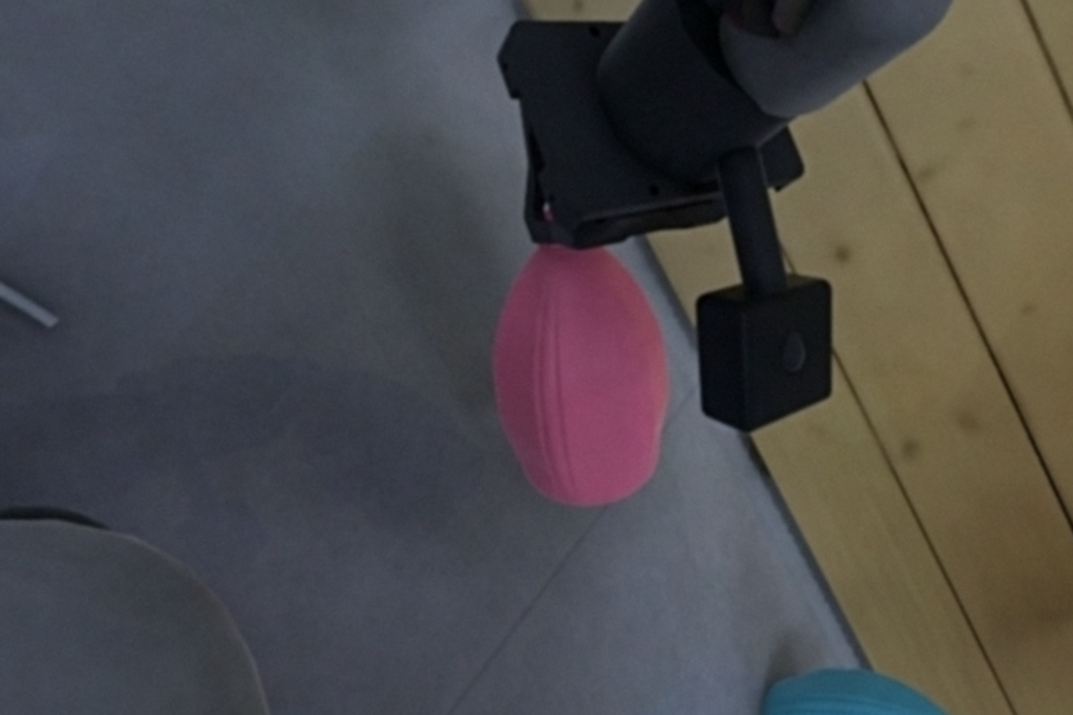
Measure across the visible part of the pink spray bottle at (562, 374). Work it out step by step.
Physical size: about 8.5 cm
Endpoints: (494, 374), (667, 374)
Size in the image = 667 - 494 = 173 px
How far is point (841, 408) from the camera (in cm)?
54.8
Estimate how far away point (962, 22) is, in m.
0.427
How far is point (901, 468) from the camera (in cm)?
54.4
